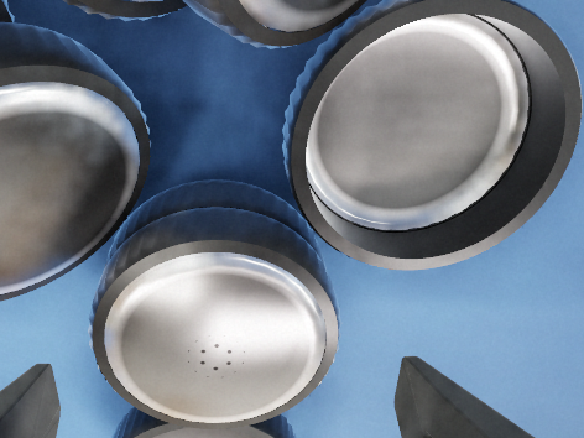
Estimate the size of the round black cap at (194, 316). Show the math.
Real size ≈ 5.4 cm
Edge pixels: (91, 307), (340, 329)
Size in the image = sqrt((340 - 91)^2 + (329 - 307)^2) = 250 px
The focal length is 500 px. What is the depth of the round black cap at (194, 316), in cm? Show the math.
Depth = focal length * real size / size in the image = 500 * 5.4 / 250 = 10.8 cm
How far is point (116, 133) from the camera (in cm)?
9.4
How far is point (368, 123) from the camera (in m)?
0.112
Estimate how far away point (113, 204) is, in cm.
10.6
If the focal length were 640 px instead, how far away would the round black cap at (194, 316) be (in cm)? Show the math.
Depth = focal length * real size / size in the image = 640 * 5.4 / 250 = 13.8 cm
